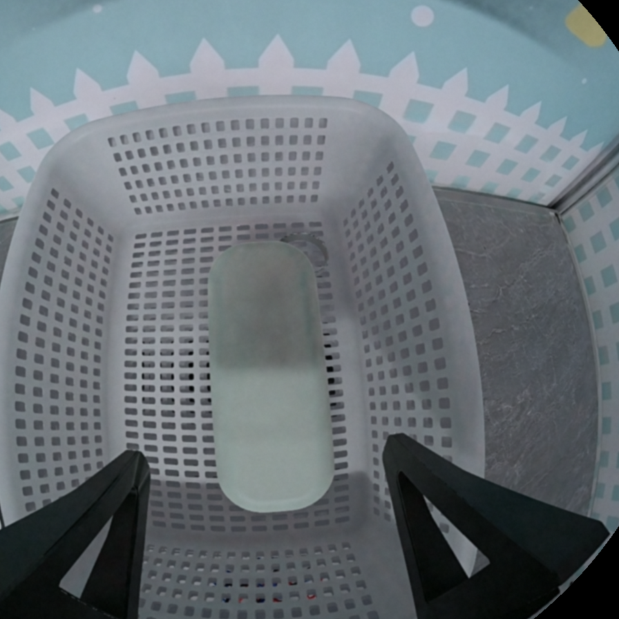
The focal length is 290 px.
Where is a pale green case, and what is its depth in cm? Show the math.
Position in the image: (269, 278)
Edges: (210, 374), (326, 371)
Apparent size = sqrt((326 - 210)**2 + (374 - 371)**2) = 116 px
Actual size ~ 7.2 cm
Distance = focal length * actual size / apparent size = 290 * 7.2 / 116 = 18.0 cm
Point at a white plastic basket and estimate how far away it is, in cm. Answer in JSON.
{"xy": [79, 153], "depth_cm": 17.6}
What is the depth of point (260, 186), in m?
0.230
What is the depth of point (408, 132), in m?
0.269
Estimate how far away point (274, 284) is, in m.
0.187
